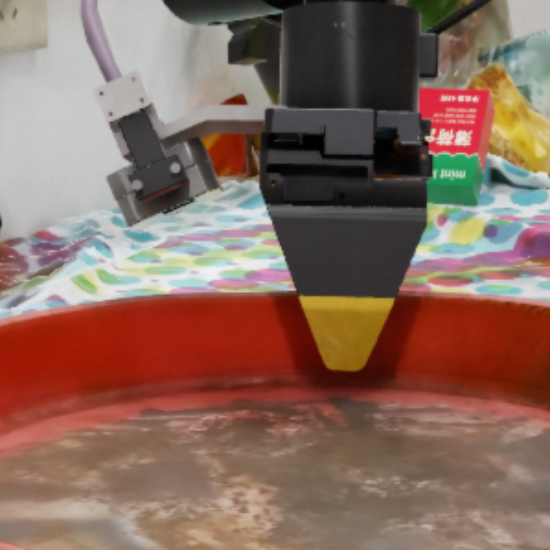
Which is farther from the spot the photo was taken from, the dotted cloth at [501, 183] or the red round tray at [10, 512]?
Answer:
the dotted cloth
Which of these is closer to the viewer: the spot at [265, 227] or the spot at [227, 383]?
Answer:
the spot at [227, 383]
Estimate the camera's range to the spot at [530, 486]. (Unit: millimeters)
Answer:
566 millimetres
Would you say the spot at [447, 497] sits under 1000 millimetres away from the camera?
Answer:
yes
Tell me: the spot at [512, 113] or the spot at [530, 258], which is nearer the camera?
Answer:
the spot at [530, 258]
